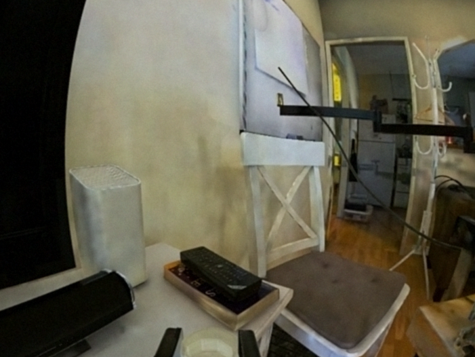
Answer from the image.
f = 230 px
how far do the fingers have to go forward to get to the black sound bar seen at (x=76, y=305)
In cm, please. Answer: 12.8 cm
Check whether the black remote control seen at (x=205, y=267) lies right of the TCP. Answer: no
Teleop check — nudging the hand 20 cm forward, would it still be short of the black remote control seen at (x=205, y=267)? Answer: yes
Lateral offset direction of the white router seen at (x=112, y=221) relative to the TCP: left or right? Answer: left
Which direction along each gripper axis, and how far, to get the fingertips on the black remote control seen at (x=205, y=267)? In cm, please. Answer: 1.8 cm left; 4.2 cm down; 27.8 cm forward
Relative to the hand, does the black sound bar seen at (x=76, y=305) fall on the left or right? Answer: left
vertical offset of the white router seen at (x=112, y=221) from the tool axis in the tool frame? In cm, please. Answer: 3.3 cm up
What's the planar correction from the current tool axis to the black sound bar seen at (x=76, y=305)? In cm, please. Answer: 16.3 cm left; 6.0 cm down
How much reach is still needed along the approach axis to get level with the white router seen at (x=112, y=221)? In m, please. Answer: 0.236 m
